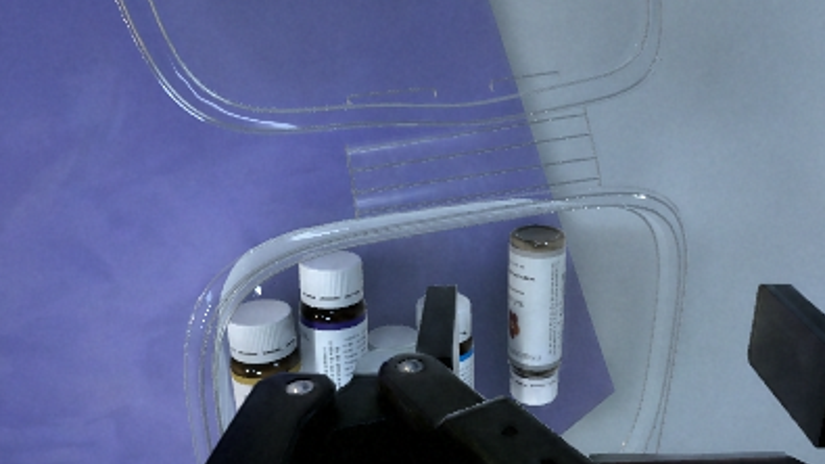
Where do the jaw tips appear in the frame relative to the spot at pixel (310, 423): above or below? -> above
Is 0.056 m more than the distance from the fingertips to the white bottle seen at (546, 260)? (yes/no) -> no
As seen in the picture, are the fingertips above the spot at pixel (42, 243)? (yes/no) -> no
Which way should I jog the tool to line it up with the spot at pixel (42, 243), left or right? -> left
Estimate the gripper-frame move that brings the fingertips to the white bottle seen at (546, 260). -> 0.003 m to the left, then 0.024 m down, then 0.095 m forward
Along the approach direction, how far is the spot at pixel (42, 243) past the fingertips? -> 0.032 m
